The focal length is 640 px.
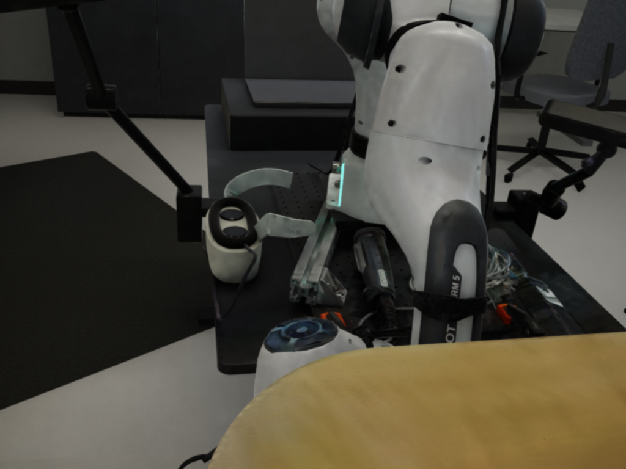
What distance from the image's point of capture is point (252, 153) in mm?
1520

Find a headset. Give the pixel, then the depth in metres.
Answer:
(231, 236), 0.974 metres

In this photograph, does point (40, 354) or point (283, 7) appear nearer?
point (283, 7)

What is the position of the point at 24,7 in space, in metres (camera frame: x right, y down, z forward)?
(-0.263, -0.207, 0.583)

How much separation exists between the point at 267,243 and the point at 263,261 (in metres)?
0.066

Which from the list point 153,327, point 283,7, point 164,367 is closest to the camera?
point 283,7

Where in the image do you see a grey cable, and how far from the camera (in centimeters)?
[495,268], 94.0 centimeters

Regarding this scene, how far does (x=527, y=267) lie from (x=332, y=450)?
32.94 inches

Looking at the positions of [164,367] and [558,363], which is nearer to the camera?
[558,363]

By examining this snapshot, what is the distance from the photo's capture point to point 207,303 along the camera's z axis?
7.160 ft

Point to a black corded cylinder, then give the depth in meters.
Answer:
[367, 252], 0.977 meters

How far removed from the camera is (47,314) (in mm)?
2064

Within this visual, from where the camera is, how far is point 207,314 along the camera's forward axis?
2.064 meters

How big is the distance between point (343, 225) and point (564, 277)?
0.380 metres

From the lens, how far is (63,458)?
155.0 cm

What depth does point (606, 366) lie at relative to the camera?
397 mm

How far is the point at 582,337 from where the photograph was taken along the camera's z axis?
16.65 inches

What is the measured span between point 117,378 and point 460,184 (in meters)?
1.497

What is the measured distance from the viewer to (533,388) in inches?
14.70

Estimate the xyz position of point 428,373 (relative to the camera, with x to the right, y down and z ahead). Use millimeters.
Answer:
(68, 82, 379)
